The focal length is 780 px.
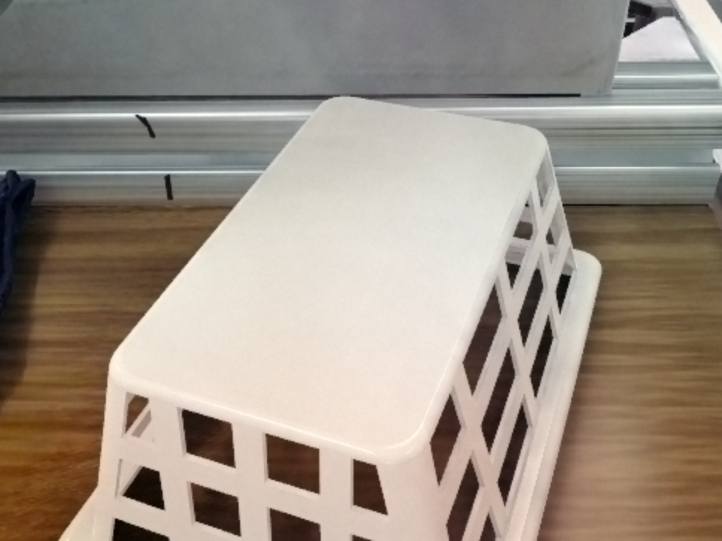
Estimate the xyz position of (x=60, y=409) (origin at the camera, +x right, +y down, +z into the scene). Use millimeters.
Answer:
(-84, 39, 223)

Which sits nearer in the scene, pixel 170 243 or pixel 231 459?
pixel 231 459

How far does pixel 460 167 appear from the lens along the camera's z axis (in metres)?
0.188

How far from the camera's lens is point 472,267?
6.34 inches

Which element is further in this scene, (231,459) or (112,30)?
(112,30)

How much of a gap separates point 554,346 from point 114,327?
135 millimetres

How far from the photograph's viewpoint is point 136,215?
289 millimetres

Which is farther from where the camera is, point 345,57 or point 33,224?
point 33,224

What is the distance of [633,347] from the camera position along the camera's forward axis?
0.228 meters

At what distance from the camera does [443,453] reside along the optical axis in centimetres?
20.4

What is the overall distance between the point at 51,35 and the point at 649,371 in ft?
0.714

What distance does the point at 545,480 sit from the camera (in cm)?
18.3

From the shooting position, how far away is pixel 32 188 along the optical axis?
0.288 m

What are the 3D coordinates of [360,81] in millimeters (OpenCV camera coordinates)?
(0, -64, 264)

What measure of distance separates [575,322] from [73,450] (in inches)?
5.60

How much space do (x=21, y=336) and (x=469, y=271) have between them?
15.4 cm

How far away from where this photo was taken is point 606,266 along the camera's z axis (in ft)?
0.838
